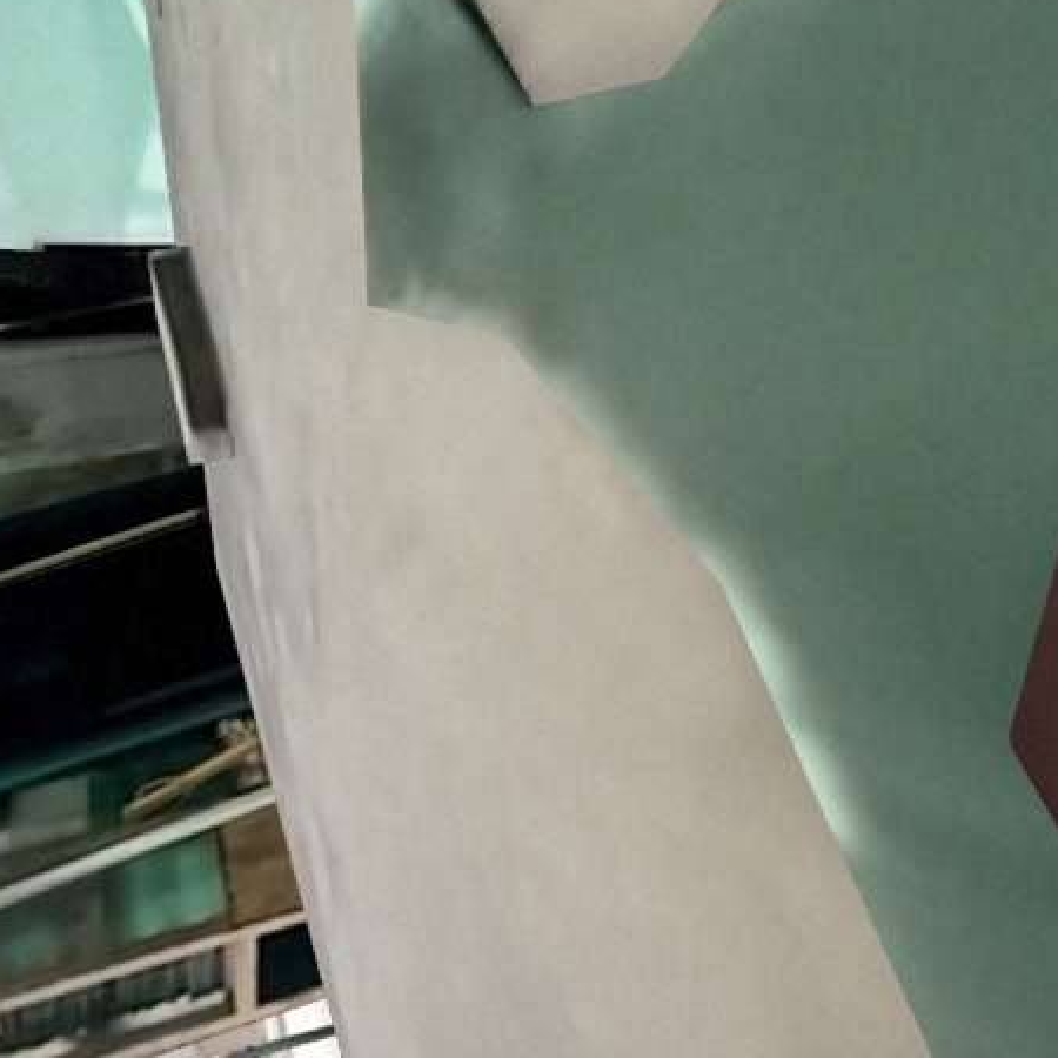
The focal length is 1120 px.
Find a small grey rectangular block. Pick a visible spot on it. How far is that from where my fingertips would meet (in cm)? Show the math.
Where the fingertips would meet: pixel (383, 634), depth ≈ 7.9 cm
Small grey rectangular block: pixel (215, 438), depth ≈ 72.8 cm
Forward = object depth − fingertip depth = 72.8 − 7.9 = 64.9 cm
Right of the fingertips ≈ -17.7 cm
Down from the fingertips ≈ -2.4 cm
Total distance = √(forward² + right² + down²) = √(64.9² + (-17.7)² + (-2.4)²) = 67.3 cm
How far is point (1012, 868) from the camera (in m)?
0.096
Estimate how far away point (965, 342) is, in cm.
9.0
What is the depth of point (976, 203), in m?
0.087
